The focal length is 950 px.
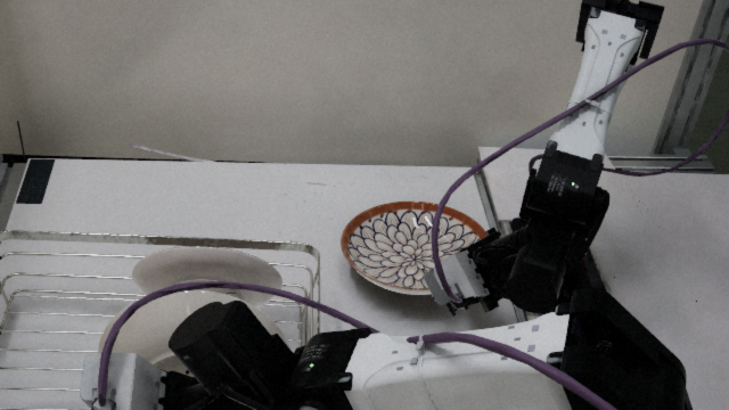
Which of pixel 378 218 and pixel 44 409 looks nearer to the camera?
pixel 44 409

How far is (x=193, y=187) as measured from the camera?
4.749 ft

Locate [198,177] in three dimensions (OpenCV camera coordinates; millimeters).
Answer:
(-256, -43, 1469)

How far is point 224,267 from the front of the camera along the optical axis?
1085 mm

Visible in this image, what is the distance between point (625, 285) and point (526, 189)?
0.38 metres

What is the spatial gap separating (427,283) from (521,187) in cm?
48.8

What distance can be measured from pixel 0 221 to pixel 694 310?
99.9 cm

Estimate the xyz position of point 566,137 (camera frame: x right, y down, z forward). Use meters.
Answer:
(0.223, -0.075, 1.050)

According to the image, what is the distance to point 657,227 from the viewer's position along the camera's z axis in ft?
4.83

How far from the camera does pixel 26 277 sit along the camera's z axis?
1261mm

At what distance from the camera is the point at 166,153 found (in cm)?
153.3

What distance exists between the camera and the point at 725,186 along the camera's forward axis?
158.2cm

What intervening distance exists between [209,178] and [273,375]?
0.72 m

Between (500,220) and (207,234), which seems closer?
(207,234)

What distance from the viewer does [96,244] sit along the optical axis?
1325 mm

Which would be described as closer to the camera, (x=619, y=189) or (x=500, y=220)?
(x=500, y=220)

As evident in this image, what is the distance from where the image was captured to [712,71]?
1588mm
